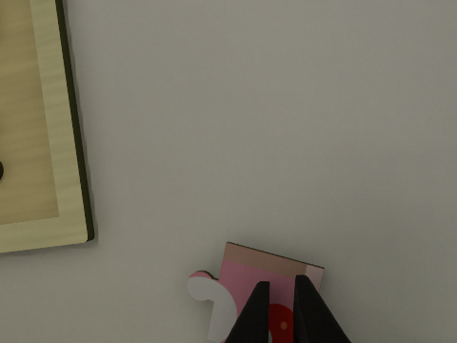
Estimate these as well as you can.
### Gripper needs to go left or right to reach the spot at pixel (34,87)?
left

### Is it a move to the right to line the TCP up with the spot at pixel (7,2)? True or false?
False.

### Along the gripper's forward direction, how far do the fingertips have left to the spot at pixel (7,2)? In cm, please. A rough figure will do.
6

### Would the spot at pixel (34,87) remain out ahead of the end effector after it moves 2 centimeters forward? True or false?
True.

